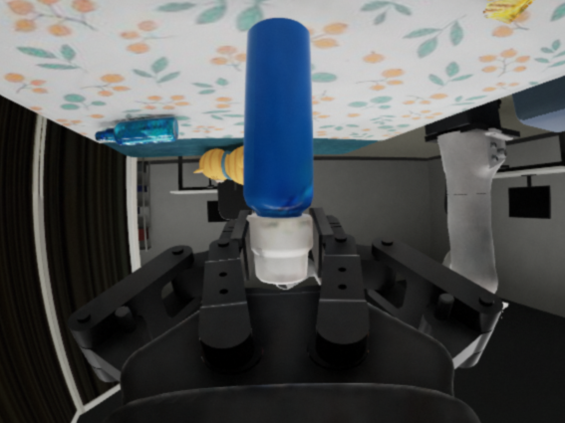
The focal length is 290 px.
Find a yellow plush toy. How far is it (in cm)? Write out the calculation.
Pixel: (216, 162)
Endpoints: (218, 149), (218, 182)
Size in pixels = 182 - 149 = 33 px
Real size ~ 8.7 cm
Distance from the camera = focal length * real size / size in pixels = 290 * 8.7 / 33 = 76.5 cm
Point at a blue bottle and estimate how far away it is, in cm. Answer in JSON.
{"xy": [276, 191], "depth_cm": 12.9}
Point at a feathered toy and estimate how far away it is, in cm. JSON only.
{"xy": [512, 4], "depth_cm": 11.0}
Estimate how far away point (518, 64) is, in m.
0.23
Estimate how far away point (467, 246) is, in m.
0.53
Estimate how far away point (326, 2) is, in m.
0.17
